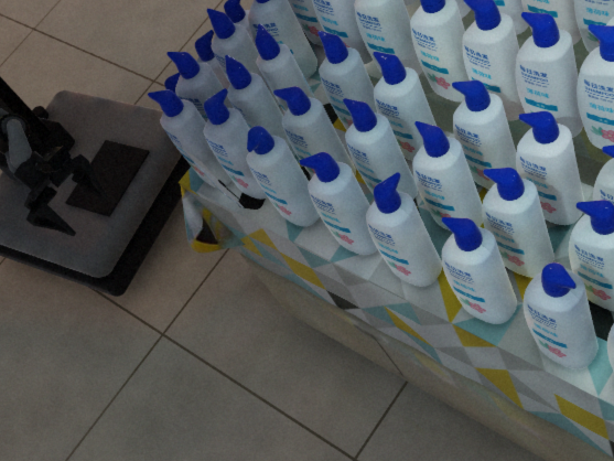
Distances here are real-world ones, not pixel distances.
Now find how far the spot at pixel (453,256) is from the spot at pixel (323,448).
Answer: 2.8 feet
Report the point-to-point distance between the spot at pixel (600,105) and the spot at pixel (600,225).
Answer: 0.7 feet
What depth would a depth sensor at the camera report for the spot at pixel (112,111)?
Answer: 8.3 feet
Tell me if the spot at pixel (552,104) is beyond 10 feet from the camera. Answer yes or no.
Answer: no
